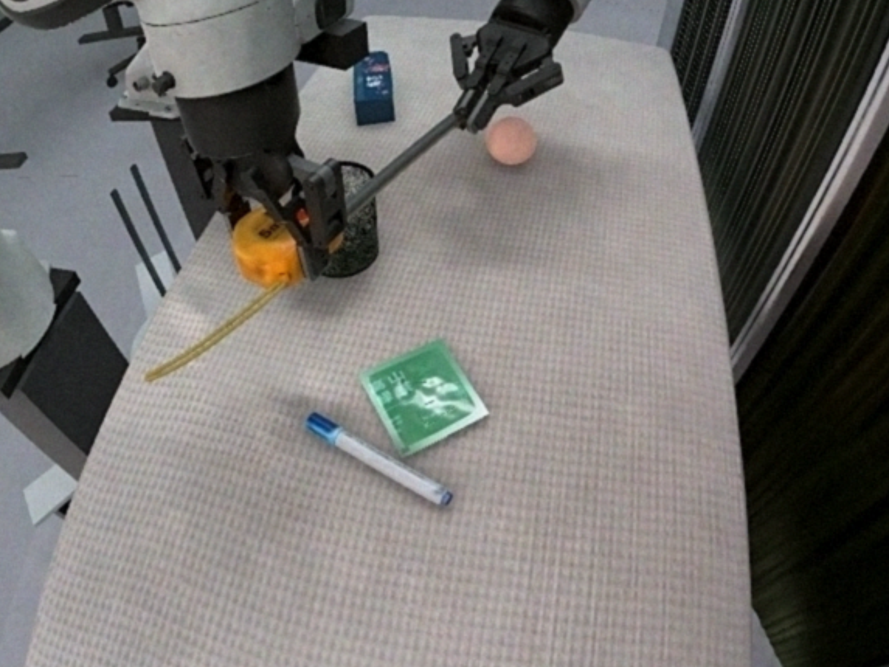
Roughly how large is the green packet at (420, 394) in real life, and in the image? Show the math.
Real span ≈ 8.5 cm
Edge pixels: (380, 416), (463, 372)
Span in the image = √((463 - 380)² + (416 - 372)²) = 94 px
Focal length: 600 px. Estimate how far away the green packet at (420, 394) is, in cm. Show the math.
Distance from the camera = focal length × real span / span in the image = 600 × 8.5 / 94 = 54.3 cm
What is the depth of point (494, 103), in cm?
53.4
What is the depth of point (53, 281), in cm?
55.7
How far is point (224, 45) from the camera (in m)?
0.246
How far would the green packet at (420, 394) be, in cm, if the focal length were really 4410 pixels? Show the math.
Distance from the camera = focal length × real span / span in the image = 4410 × 8.5 / 94 = 398.8 cm
